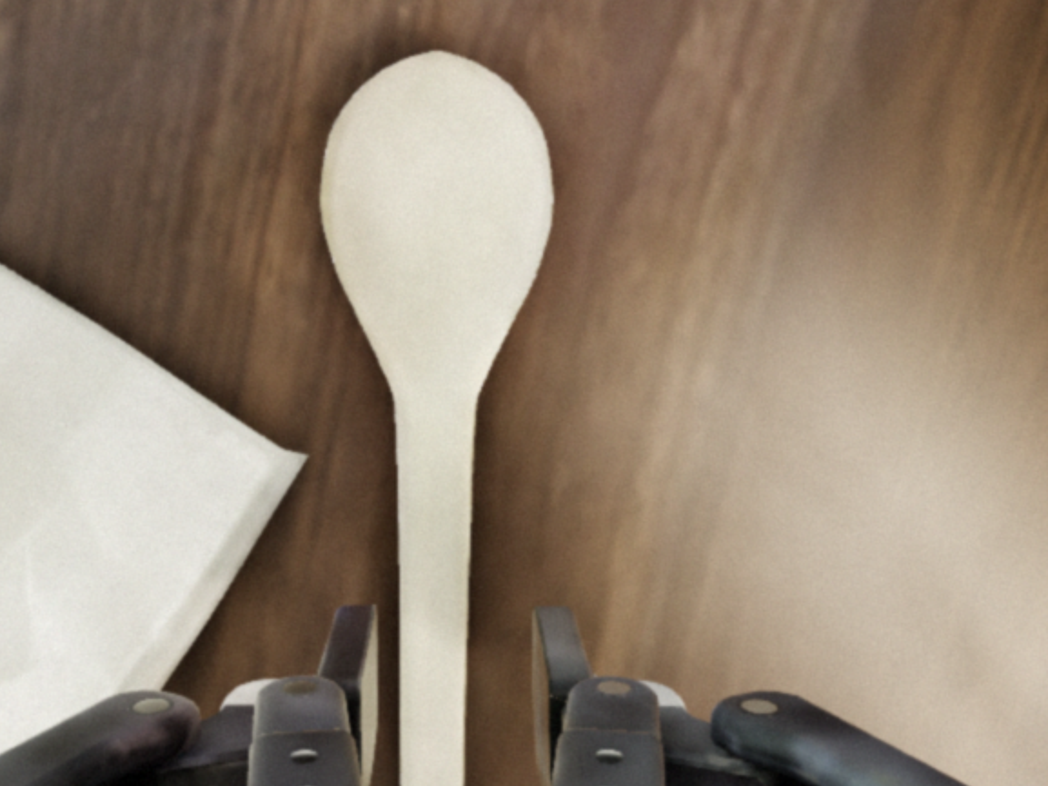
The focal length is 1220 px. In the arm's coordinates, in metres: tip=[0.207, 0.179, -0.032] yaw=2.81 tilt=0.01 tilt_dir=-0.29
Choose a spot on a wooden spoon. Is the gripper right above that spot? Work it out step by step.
Wooden spoon: pixel (435, 289)
Going straight down, the gripper lands at: (456, 642)
Error right in the picture ≈ -0.003 m
Error up in the picture ≈ 0.062 m
Picture right, in the arm's axes = (cos(yaw), sin(yaw)) = (cos(2.81), sin(2.81)) = (-0.946, 0.326)
Picture up, in the arm's axes = (-sin(yaw), cos(yaw)) = (-0.326, -0.946)
Move = error right × picture right + error up × picture up = -0.003 × (-0.946, 0.326) + 0.062 × (-0.326, -0.946) = (-0.017, -0.060) m
Target = tip + move = (0.207, 0.179) + (-0.017, -0.060) = (0.190, 0.119) m
Length of the move = √((-0.017)² + (-0.060)²) = 0.062 m
Lined up (within 0.02 m)? 0.062 ≥ 0.02, so no
